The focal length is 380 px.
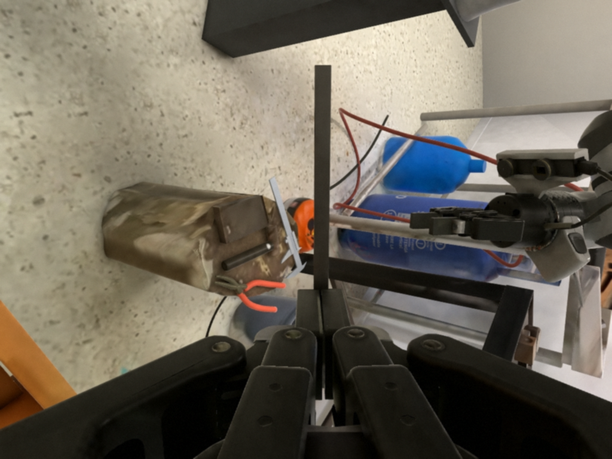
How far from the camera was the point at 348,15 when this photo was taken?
2.694 ft

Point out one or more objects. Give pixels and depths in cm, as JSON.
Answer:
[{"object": "red handled pliers", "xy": [251, 305], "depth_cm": 75.3}, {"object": "dark grey thin strip", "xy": [321, 120], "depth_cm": 13.1}, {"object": "silver vernier caliper", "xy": [293, 244], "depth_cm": 83.6}, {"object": "red gas hose", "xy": [412, 137], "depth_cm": 117.8}, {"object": "hammer", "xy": [272, 241], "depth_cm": 76.7}, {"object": "dark brown block", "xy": [233, 225], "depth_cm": 68.0}]

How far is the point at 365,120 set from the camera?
1270 mm

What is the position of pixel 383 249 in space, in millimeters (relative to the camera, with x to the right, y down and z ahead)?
(305, 79, 1515)

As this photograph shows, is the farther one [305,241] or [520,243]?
[305,241]

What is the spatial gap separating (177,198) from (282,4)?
1.635 feet

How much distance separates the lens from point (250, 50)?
1.065 meters

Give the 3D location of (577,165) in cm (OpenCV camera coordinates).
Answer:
(33.0, -7.8, 46.7)

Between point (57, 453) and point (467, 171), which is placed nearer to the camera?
point (57, 453)

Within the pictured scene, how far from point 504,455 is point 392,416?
3.5 centimetres

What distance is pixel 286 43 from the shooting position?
0.989 metres

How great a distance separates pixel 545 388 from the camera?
0.077m

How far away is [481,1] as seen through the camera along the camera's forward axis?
0.637 metres

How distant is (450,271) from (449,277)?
429 millimetres

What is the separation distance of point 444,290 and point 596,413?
937 mm

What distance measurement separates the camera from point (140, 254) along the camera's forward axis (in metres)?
0.809

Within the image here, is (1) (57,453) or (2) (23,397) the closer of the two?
(1) (57,453)

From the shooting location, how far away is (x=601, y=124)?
1.651 ft
